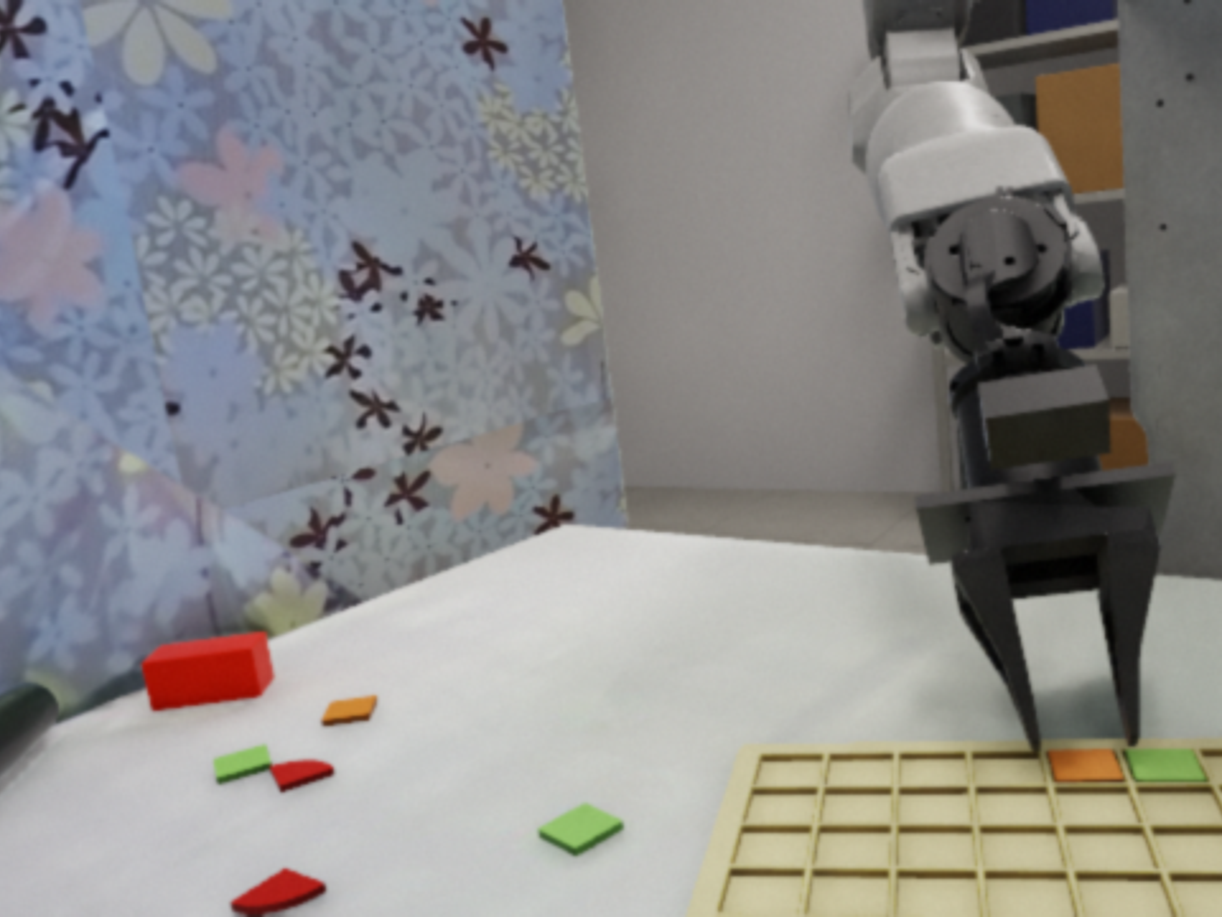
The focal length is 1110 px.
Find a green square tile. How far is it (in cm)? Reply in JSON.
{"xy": [589, 824], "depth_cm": 44.4}
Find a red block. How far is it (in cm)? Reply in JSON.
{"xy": [250, 653], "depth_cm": 62.4}
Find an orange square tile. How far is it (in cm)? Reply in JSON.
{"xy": [1093, 762], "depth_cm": 43.9}
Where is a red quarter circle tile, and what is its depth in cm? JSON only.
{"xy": [263, 902], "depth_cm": 41.5}
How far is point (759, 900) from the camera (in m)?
0.381
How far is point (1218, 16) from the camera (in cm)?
66.7
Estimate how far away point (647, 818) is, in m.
0.452
